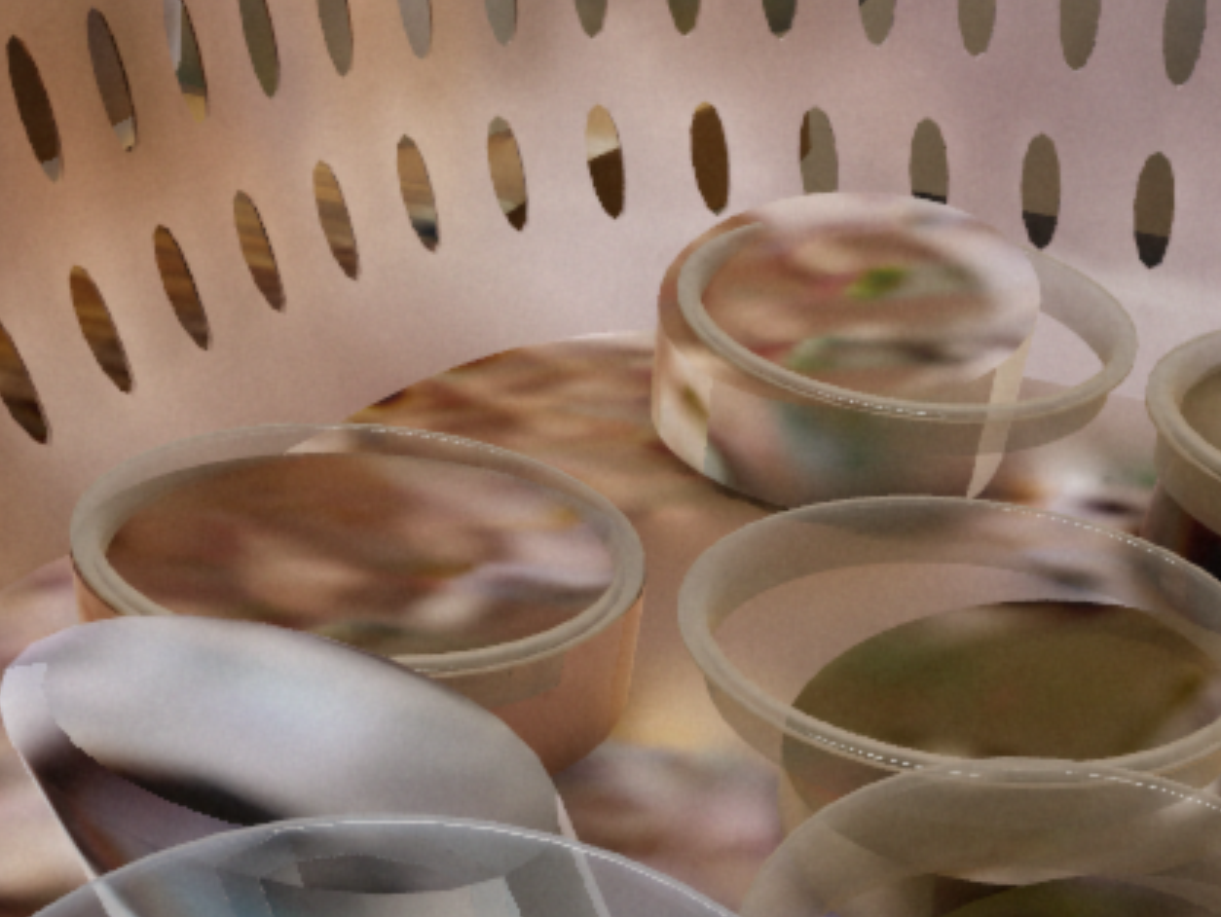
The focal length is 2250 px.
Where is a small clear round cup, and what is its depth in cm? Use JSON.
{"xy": [749, 366], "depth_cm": 21.1}
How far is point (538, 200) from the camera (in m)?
0.260
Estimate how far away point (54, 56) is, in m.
0.213
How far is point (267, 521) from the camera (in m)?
0.182
